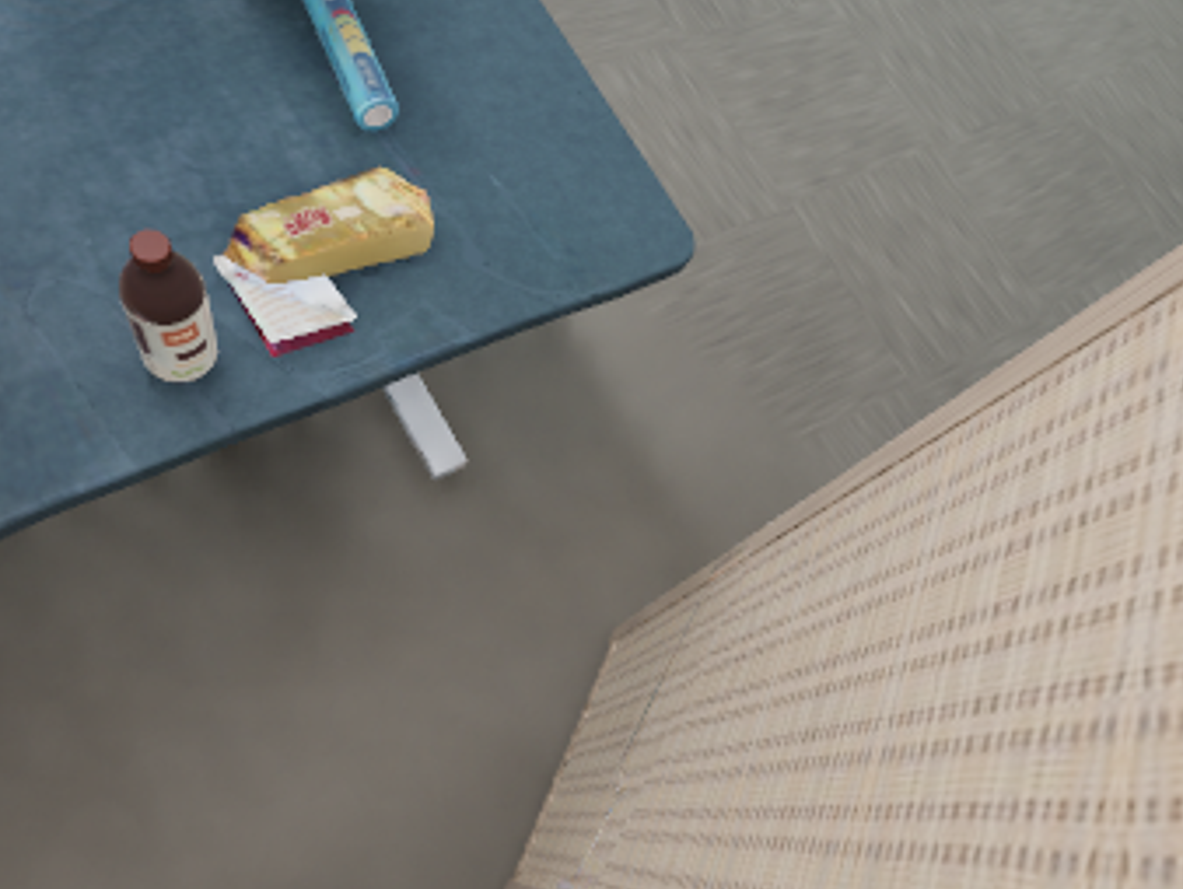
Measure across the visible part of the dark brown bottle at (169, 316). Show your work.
True size ≈ 6.6 cm
Edge pixels: (130, 324), (209, 309)
Apparent size = √((209 − 130)² + (324 − 309)²) = 80 px
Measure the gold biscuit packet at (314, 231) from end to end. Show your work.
True size ≈ 22.1 cm
Edge pixels: (224, 254), (430, 203)
Apparent size = √((430 − 224)² + (254 − 203)²) = 212 px
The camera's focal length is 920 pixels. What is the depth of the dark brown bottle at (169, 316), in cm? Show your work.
Depth = focal length × true size ÷ apparent size = 920 × 6.6 ÷ 80 = 75.9 cm
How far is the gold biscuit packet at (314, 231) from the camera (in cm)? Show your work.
Depth = focal length × true size ÷ apparent size = 920 × 22.1 ÷ 212 = 95.9 cm
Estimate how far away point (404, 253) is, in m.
0.99
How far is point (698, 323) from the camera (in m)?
1.98
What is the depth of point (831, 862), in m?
0.62
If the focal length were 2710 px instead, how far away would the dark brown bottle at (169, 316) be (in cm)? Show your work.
Depth = focal length × true size ÷ apparent size = 2710 × 6.6 ÷ 80 = 223.6 cm
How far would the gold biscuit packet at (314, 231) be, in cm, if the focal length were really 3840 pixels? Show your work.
Depth = focal length × true size ÷ apparent size = 3840 × 22.1 ÷ 212 = 400.3 cm
